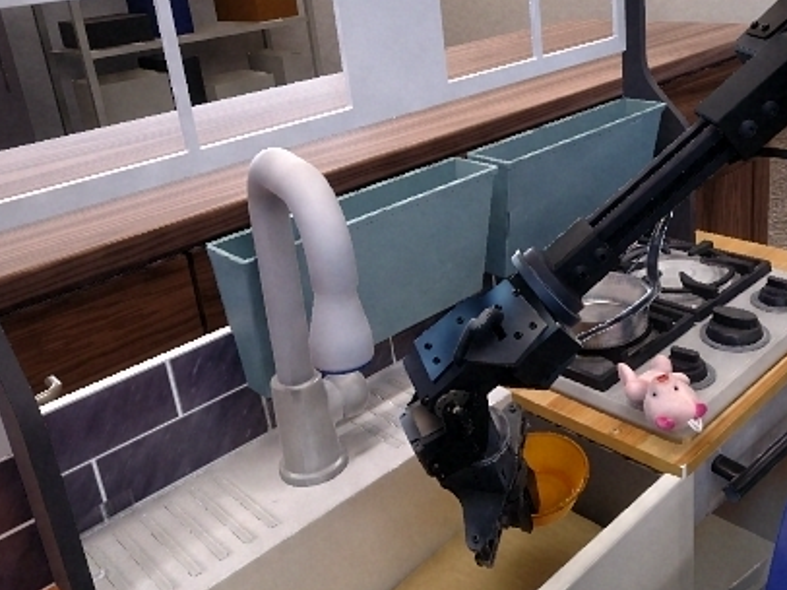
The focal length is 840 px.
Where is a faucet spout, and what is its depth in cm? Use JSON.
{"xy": [280, 167], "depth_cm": 47.4}
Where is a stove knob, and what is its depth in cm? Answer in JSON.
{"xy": [737, 332], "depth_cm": 69.7}
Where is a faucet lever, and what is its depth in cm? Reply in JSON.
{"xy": [351, 391], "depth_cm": 60.9}
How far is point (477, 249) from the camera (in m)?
0.738
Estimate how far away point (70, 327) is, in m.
0.664
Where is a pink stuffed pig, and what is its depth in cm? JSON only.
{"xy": [673, 414], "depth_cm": 58.3}
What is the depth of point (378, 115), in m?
0.681
